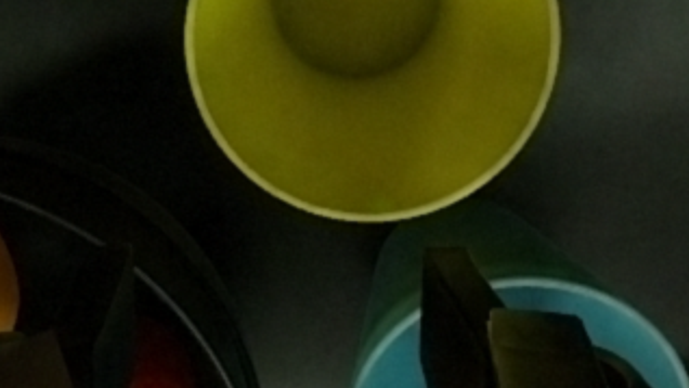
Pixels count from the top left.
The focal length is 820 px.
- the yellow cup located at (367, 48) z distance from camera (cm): 25
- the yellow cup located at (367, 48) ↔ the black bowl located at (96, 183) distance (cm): 10
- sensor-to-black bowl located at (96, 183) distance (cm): 20
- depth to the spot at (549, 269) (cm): 19
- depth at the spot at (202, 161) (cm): 27
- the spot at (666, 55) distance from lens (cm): 26
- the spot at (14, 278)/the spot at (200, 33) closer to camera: spot at (200, 33)
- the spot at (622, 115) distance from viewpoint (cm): 26
